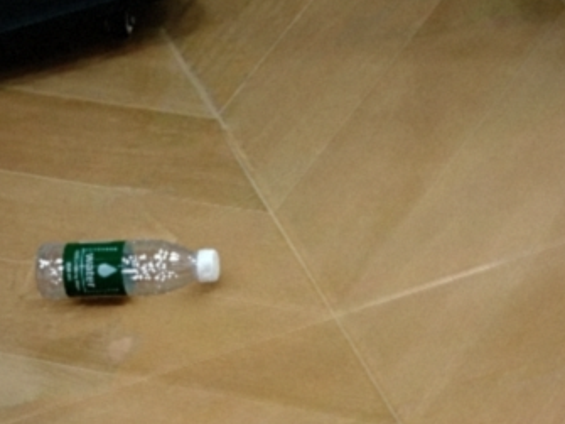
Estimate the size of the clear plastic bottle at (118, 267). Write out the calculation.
True size ≈ 16.2 cm
Edge pixels: (35, 271), (197, 265)
Size in pixels = √((197 - 35)² + (271 - 265)²) = 162 px
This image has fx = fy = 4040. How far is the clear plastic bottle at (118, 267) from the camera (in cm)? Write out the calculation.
Distance = focal length × true size / size in pixels = 4040 × 16.2 / 162 = 404.0 cm
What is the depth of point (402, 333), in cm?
389.5
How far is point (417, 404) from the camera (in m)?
3.802
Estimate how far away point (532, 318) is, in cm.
387.9
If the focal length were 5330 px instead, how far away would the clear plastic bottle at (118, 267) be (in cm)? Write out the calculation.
Distance = focal length × true size / size in pixels = 5330 × 16.2 / 162 = 533.0 cm
